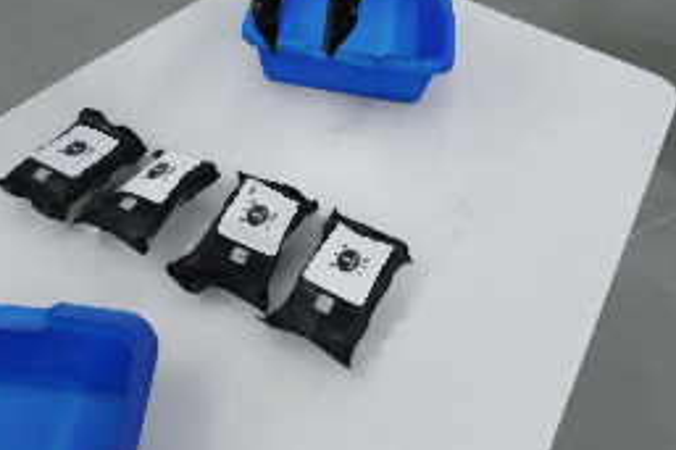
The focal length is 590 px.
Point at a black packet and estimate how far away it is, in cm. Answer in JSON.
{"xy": [259, 209], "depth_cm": 52.5}
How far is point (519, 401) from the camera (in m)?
0.466
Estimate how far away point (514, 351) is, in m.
0.495
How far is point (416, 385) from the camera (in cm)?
46.9
